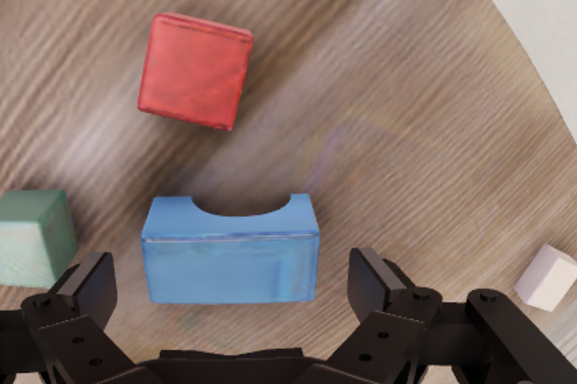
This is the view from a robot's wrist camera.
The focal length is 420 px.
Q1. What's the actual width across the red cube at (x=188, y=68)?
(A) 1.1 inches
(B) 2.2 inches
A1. (A) 1.1 inches

